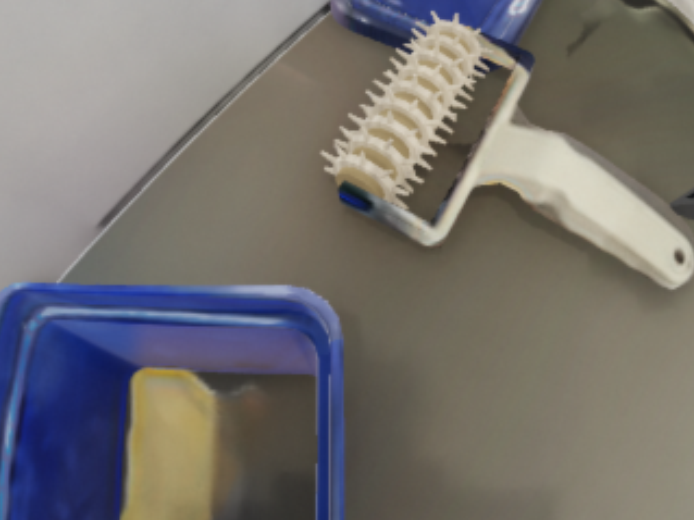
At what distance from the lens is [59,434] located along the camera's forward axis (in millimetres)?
153

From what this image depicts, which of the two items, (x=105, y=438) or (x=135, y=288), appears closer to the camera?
(x=135, y=288)

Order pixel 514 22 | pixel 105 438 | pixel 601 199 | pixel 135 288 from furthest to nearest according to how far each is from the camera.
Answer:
pixel 514 22 > pixel 601 199 > pixel 105 438 > pixel 135 288

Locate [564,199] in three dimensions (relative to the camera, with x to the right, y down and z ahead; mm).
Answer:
(96, -25, 213)

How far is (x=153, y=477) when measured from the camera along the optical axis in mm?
188

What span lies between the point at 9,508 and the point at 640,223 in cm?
26.9

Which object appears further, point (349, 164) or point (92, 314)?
point (349, 164)

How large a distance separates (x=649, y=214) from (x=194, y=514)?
237mm

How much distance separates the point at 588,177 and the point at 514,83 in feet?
0.195

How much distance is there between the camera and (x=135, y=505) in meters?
0.185

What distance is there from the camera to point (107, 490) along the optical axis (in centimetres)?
17.8

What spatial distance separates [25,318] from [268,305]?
8.1 cm

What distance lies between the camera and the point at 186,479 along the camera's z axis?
0.188 metres

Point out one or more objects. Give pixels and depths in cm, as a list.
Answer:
- white spiked dough roller (373, 157): 21.9 cm
- blue plastic tub (44, 477): 14.1 cm

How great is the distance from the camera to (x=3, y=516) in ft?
0.388

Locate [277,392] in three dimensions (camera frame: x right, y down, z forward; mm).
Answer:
(-27, 53, 200)

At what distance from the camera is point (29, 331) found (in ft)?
0.461

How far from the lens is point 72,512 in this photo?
153 mm
